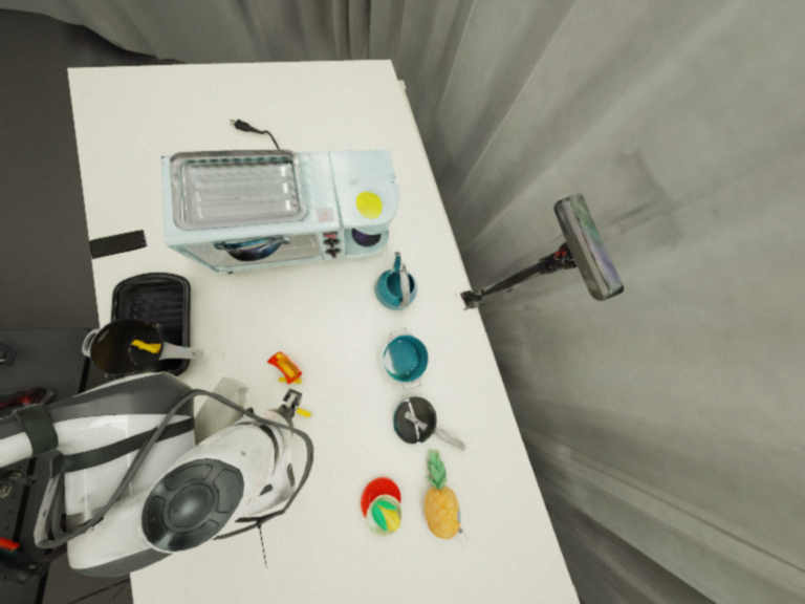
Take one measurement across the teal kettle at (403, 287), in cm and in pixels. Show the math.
Actual span ≈ 11.1 cm
Edge pixels: (382, 272), (416, 297)
Apparent span = √((416 - 382)² + (297 - 272)²) = 42 px
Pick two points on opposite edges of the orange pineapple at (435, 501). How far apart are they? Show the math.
Actual span ≈ 8.1 cm
Edge pixels: (423, 506), (455, 495)
Apparent span = √((455 - 423)² + (506 - 495)²) = 34 px
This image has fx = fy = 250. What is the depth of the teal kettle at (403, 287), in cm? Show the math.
Distance from the camera = focal length × actual span / apparent span = 250 × 11.1 / 42 = 66.1 cm
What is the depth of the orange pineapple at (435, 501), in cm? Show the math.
Distance from the camera = focal length × actual span / apparent span = 250 × 8.1 / 34 = 59.6 cm
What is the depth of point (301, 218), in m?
0.51
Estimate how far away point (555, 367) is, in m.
0.74
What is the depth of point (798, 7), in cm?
28.9
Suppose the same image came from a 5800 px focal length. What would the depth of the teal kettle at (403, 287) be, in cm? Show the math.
Distance from the camera = focal length × actual span / apparent span = 5800 × 11.1 / 42 = 1532.9 cm
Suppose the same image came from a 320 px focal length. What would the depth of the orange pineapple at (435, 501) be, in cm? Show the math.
Distance from the camera = focal length × actual span / apparent span = 320 × 8.1 / 34 = 76.2 cm
